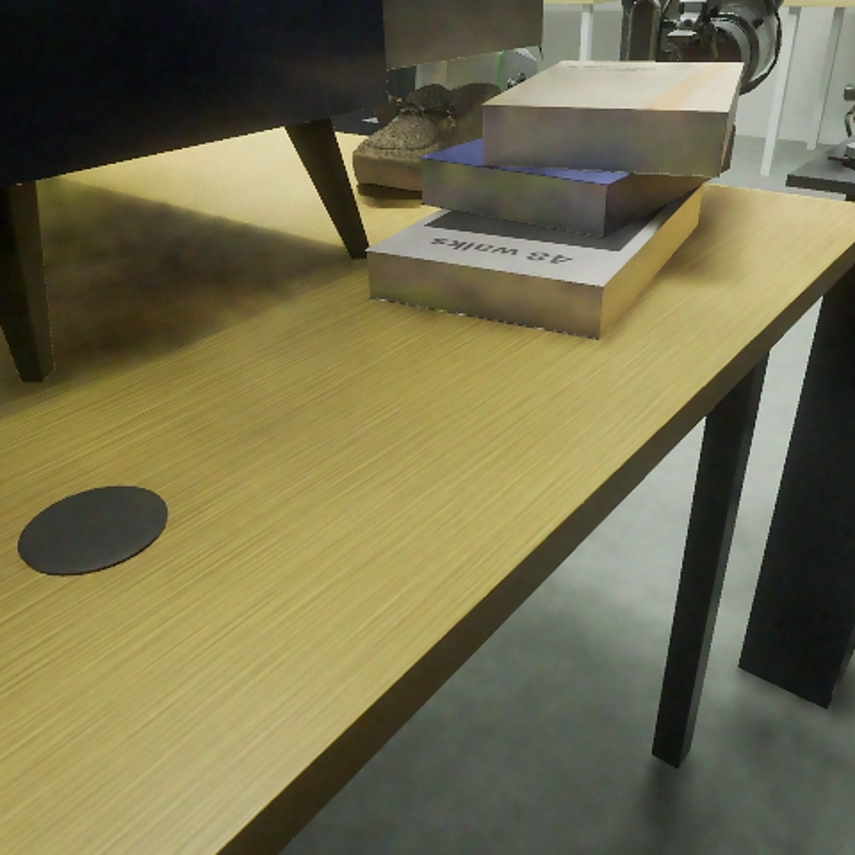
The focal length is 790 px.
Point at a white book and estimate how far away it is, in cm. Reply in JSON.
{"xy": [540, 268], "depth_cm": 50.9}
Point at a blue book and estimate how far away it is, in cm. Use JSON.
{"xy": [476, 195], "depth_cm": 60.8}
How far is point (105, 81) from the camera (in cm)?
42.4
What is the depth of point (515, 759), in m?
1.087
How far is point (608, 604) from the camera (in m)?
1.339
